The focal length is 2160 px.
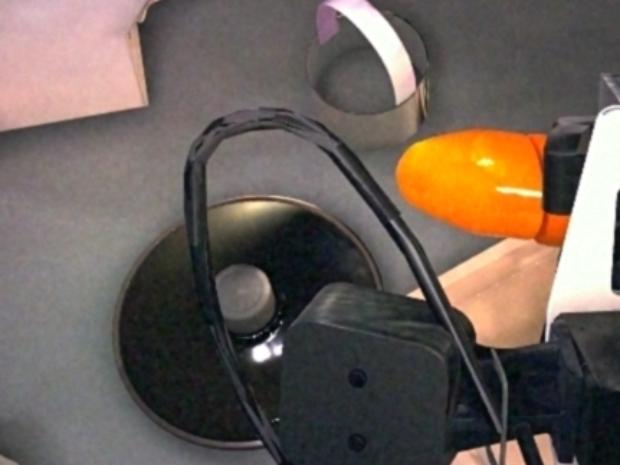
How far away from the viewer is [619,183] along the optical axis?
0.59 m

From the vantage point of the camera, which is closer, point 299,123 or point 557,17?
point 299,123

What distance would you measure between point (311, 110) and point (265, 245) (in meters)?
0.08

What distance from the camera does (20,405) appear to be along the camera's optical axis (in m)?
0.94

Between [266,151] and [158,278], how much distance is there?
3.30 inches

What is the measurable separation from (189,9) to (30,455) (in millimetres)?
231

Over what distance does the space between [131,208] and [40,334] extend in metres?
0.07

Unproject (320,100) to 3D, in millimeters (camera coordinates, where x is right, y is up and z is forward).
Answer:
(4, 59, 957)

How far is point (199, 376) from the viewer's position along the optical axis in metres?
0.92

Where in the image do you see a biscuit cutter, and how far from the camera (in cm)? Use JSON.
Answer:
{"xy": [371, 23], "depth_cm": 92.3}

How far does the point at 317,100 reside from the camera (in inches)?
37.85

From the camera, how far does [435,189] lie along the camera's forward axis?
70.5 centimetres

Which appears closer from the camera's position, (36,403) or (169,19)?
(36,403)

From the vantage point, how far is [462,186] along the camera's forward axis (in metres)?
0.70

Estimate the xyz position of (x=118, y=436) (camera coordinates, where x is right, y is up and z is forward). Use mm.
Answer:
(-82, -88, 927)

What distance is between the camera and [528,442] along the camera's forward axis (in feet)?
1.86

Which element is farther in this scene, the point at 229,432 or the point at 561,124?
the point at 229,432

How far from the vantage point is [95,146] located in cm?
99.3
